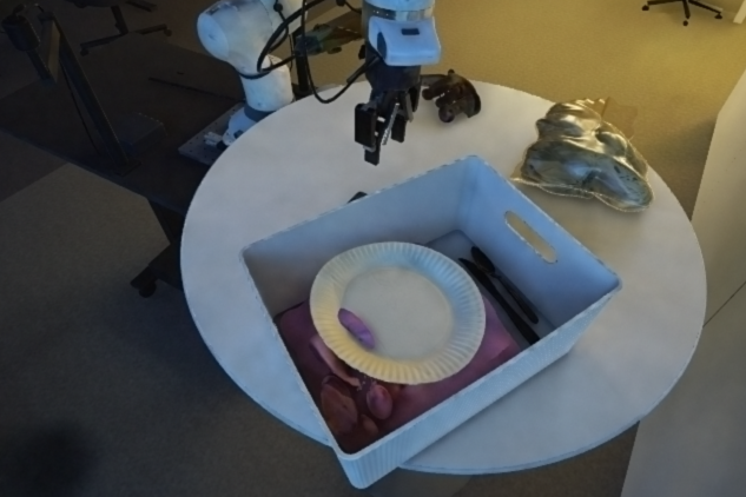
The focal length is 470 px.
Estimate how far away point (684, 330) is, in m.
0.704
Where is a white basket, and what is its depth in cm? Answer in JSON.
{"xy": [461, 197], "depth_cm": 77.1}
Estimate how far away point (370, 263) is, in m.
0.656
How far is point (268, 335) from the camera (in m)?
0.684
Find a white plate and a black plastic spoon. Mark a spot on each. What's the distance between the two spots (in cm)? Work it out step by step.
White plate: pixel (434, 338), depth ≈ 58.1 cm
Black plastic spoon: pixel (482, 262), depth ≈ 77.6 cm
Offset in the image plane ≈ 12.6 cm
Depth offset = 77.6 − 58.1 = 19.5 cm
Straight-line distance = √(offset in the image plane² + depth offset²) = √(12.6² + 19.5²) = 23.2 cm
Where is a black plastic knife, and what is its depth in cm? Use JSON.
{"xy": [523, 325], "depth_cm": 69.5}
